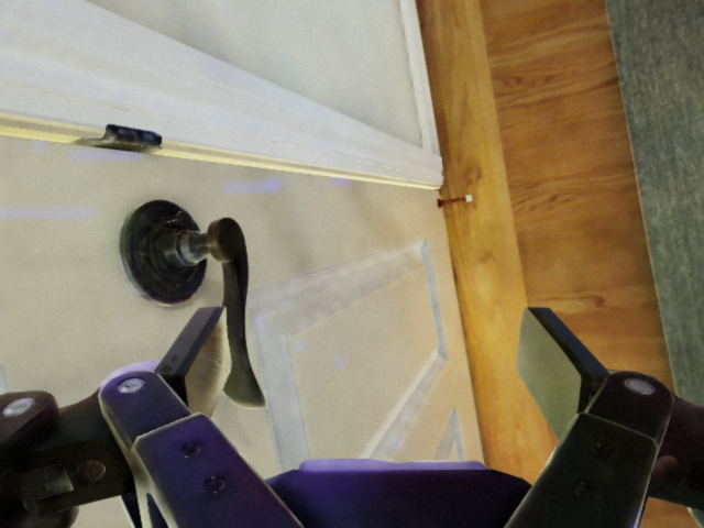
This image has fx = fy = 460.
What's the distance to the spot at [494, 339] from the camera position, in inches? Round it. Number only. 44
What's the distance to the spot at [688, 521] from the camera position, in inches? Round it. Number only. 40
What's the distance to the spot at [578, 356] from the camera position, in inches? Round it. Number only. 4
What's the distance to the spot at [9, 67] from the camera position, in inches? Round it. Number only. 8
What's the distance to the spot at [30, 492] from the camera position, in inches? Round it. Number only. 3
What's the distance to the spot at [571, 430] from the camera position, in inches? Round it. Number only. 3
